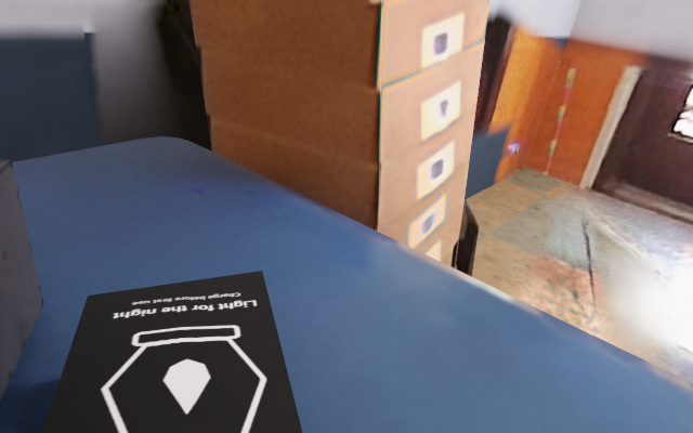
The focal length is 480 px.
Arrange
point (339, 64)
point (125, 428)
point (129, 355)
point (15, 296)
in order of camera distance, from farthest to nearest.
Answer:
point (339, 64)
point (15, 296)
point (129, 355)
point (125, 428)

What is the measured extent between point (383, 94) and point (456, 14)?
158 millimetres

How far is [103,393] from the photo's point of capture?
5.88 inches

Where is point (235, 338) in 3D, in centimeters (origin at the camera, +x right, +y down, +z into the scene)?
(-4.2, 4.6, 18.1)

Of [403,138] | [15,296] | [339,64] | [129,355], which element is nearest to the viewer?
[129,355]

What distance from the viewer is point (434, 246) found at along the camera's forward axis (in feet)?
2.435

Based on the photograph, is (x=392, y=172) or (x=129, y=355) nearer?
(x=129, y=355)

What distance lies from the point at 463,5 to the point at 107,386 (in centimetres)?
59.6

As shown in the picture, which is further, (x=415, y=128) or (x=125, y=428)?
(x=415, y=128)

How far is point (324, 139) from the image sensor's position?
0.595m

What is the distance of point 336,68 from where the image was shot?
1.796ft

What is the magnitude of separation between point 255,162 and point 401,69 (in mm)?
241

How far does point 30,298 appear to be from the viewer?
0.246 metres

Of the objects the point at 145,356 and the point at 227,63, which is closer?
the point at 145,356

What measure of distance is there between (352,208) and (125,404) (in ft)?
1.589

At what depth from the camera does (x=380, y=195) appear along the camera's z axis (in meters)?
0.596

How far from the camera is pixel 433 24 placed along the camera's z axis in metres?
0.568

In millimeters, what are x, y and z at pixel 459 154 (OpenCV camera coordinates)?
(169, -93, 710)

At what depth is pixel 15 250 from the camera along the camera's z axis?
0.749ft

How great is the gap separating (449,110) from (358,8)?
21.0 cm

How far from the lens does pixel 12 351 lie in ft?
0.729

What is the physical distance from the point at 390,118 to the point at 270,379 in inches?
17.33

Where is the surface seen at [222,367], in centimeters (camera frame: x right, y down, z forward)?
(-4.4, 5.3, 16.7)
